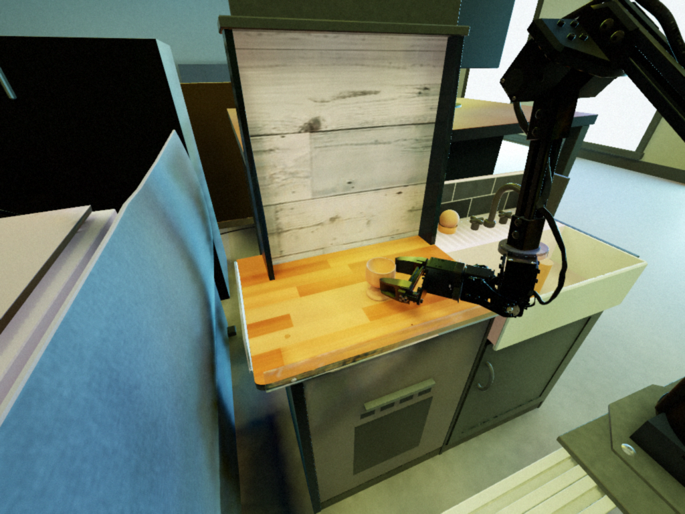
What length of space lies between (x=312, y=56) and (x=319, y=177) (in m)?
0.170

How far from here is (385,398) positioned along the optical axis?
0.493 metres

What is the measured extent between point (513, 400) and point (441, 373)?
37.6cm

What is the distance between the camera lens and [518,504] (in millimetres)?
202

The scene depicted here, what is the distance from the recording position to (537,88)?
25.4 cm

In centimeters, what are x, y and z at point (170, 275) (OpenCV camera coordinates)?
(-22.2, 2.4, 37.7)

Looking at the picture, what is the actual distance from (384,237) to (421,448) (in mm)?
509

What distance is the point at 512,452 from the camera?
2.525 ft

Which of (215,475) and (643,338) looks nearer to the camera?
(215,475)

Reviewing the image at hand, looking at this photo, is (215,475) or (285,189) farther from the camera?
(285,189)

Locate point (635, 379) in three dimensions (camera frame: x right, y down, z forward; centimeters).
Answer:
(95.1, 39.8, 94.4)

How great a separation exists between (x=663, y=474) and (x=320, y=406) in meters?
0.360

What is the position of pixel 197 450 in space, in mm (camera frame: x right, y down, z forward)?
(-152, 202, 305)

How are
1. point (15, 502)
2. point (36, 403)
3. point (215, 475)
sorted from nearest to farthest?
point (15, 502)
point (36, 403)
point (215, 475)

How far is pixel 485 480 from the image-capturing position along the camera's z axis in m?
0.717

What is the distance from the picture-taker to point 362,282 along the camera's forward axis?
0.508 m

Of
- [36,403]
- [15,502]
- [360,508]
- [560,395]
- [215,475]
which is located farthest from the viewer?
[560,395]

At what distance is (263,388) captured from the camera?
1.148 ft

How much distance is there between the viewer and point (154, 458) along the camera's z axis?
0.221 m

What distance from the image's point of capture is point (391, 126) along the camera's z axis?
49.8 cm

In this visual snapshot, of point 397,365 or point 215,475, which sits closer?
point 215,475

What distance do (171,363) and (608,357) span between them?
1337 mm

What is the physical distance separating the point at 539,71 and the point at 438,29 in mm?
251
